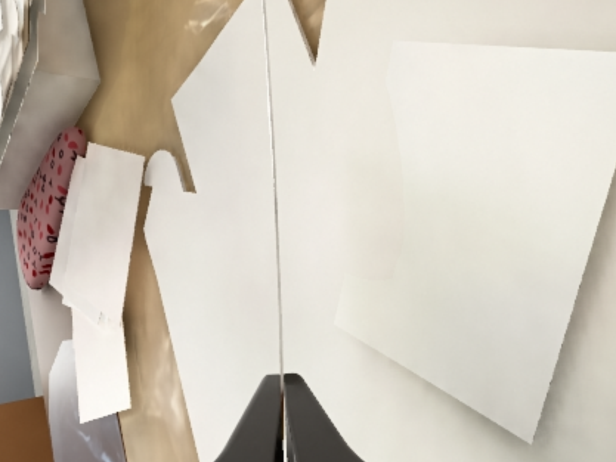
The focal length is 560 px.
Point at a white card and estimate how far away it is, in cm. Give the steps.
Position in the image: (514, 279)
Edge pixels: (421, 377), (521, 47)
Size in the image = sqrt((521 - 421)**2 + (377 - 47)**2) = 345 px
Physical size ~ 12.0 cm
Depth = focal length * physical size / size in the image = 560 * 12.0 / 345 = 19.5 cm
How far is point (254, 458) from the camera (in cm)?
7.3
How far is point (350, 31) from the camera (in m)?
0.236
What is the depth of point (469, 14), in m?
0.195
